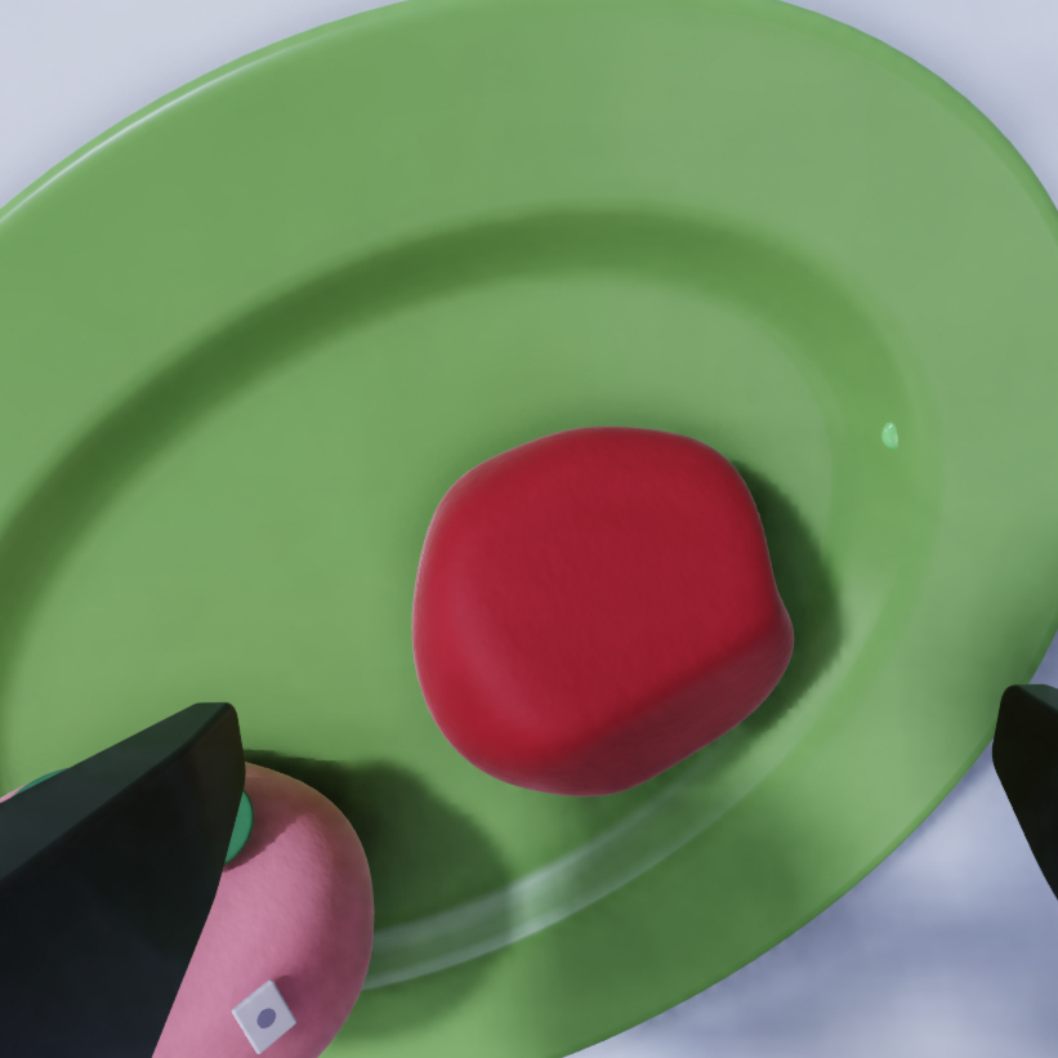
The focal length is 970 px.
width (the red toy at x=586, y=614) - 0.049 metres
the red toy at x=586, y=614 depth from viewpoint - 0.119 metres
